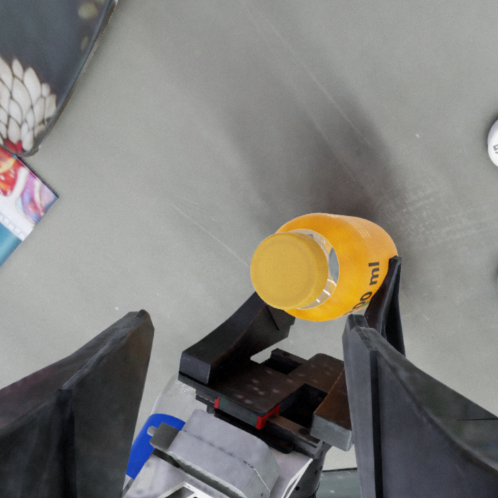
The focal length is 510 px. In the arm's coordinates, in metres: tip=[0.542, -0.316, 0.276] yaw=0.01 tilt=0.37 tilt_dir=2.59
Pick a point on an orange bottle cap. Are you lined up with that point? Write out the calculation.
Orange bottle cap: pixel (297, 281)
Going straight down, the gripper lands at: (378, 60)
Gap right in the picture ~ -0.009 m
Gap up in the picture ~ -0.071 m
Picture right, in the arm's axes = (cos(yaw), sin(yaw)) = (cos(0.01), sin(0.01)) = (1.000, 0.010)
Picture up, in the arm's axes = (-sin(yaw), cos(yaw)) = (-0.010, 1.000)
Move = gap right * picture right + gap up * picture up = -0.009 * (1.000, 0.010) + (-0.071) * (-0.010, 1.000) = (-0.008, -0.071) m
Goal = tip + move = (0.542, -0.316) + (-0.008, -0.071) = (0.534, -0.387) m
Length of the move = sqrt((-0.008)**2 + (-0.071)**2) = 0.071 m
Lined up (within 0.02 m)? 0.071 >= 0.02, so no
